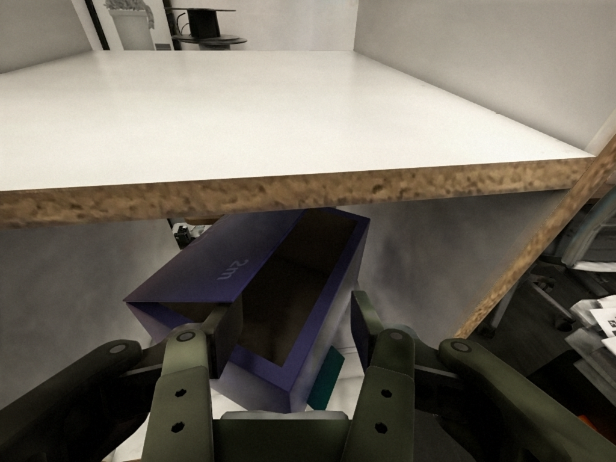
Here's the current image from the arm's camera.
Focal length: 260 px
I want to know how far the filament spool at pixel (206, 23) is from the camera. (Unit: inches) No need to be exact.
29 in.
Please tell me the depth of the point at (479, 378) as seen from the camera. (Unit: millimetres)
69 mm.
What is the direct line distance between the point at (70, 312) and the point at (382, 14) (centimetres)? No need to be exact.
37 cm.
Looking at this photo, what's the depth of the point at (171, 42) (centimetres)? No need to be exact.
91 cm.
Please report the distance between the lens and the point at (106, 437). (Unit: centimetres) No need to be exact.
8 cm.
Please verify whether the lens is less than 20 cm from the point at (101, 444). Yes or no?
Yes.
